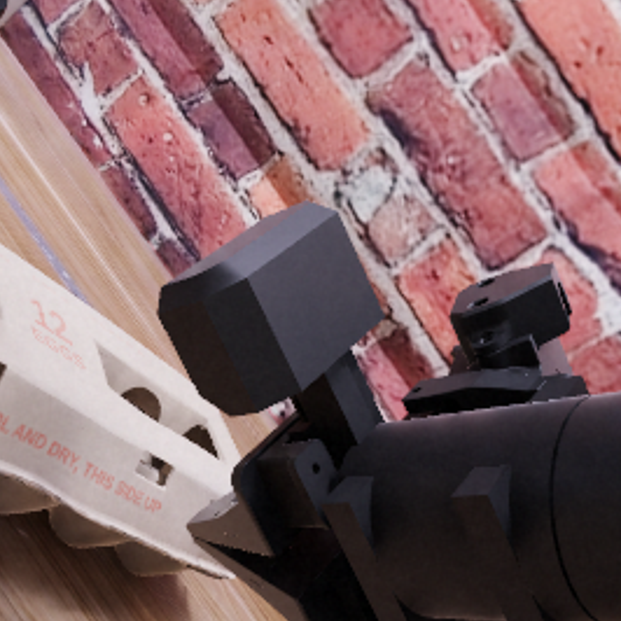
* **d(the surface at (x=274, y=416), the surface at (x=87, y=148)) (centimetres):** 32.8
* **line length the surface at (x=344, y=517) to the beige egg carton seen at (x=54, y=372) (centimetres):** 13.5
* **the beige egg carton seen at (x=54, y=372) depth (from camera) (centimetres):** 33.1
* **the surface at (x=344, y=323) camera range (centimetres):** 26.4
